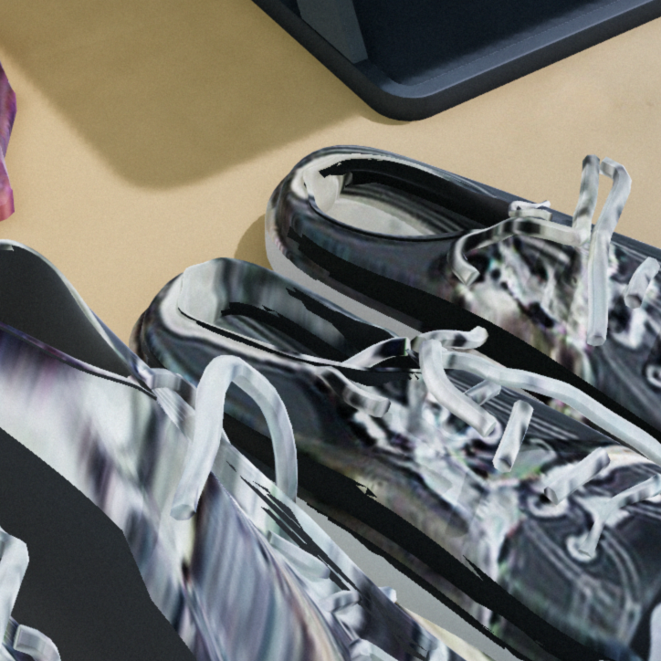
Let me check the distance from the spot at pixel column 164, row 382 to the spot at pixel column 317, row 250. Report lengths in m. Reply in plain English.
roughly 0.181 meters
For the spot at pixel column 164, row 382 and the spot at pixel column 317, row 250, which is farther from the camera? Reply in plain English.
I'd go with the spot at pixel column 317, row 250.
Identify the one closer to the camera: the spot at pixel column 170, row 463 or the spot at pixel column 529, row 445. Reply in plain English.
Should be the spot at pixel column 170, row 463.
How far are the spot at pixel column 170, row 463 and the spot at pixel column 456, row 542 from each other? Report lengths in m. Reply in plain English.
Estimated: 0.116 meters.
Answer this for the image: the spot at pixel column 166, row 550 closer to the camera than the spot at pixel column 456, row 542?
yes
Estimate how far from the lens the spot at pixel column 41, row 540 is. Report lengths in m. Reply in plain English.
0.432 meters.
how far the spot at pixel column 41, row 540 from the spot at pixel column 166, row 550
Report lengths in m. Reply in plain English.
Around 0.039 meters.
